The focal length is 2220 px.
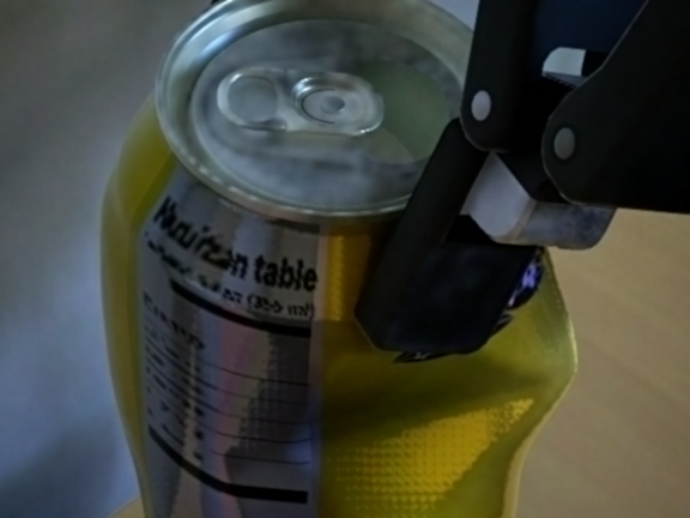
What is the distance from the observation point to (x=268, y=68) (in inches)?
13.51

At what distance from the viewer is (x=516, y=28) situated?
0.295 metres

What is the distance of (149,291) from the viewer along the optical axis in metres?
0.342

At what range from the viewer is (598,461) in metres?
0.514

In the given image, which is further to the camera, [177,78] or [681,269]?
[681,269]

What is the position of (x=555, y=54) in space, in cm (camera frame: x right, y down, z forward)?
(12.0, -11.7, 127.3)

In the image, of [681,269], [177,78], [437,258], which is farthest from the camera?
[681,269]

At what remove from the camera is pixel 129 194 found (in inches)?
13.41

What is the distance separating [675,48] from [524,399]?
102 mm

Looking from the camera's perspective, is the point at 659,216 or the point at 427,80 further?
the point at 659,216

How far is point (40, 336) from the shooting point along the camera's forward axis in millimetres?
1031

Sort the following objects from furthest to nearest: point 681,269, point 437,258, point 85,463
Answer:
1. point 85,463
2. point 681,269
3. point 437,258

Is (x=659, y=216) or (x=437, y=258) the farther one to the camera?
(x=659, y=216)

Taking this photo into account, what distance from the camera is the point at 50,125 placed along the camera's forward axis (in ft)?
3.149

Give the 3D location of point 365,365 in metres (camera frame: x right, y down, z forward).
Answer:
(0.003, 0.016, 0.336)

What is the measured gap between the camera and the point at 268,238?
1.064 ft

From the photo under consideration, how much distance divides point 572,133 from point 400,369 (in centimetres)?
6.9

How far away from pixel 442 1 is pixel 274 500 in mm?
815

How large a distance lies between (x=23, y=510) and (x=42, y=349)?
0.099 m

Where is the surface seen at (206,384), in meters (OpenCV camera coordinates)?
(-0.021, 0.019, 0.344)

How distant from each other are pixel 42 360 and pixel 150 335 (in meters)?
0.702

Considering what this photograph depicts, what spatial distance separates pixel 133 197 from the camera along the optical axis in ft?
1.114

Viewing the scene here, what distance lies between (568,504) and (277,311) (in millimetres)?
193
